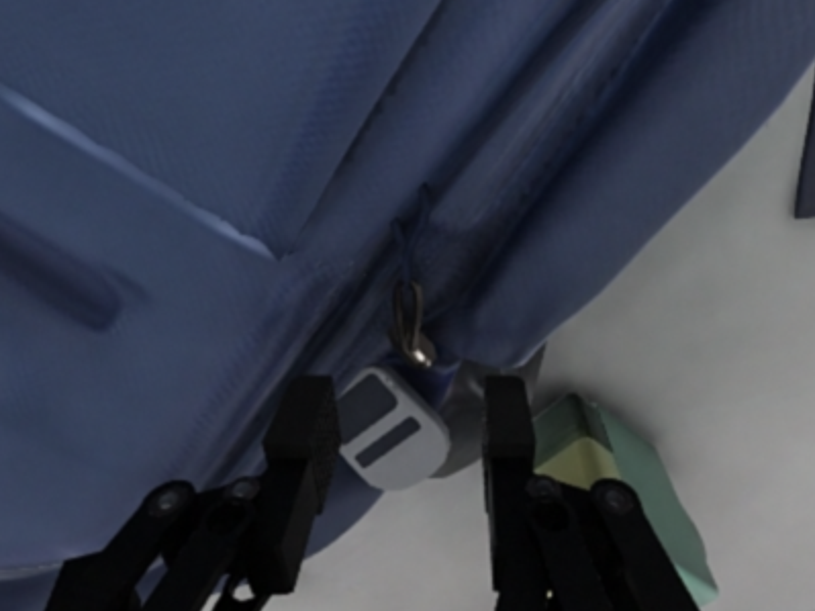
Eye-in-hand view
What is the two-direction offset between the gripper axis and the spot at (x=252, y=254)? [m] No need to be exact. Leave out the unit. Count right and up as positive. [-0.04, 0.02]
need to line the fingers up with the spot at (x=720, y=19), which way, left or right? right
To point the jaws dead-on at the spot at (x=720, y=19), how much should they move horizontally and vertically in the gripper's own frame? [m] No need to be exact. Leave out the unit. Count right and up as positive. [0.06, 0.07]
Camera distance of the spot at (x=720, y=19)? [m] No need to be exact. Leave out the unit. 0.09
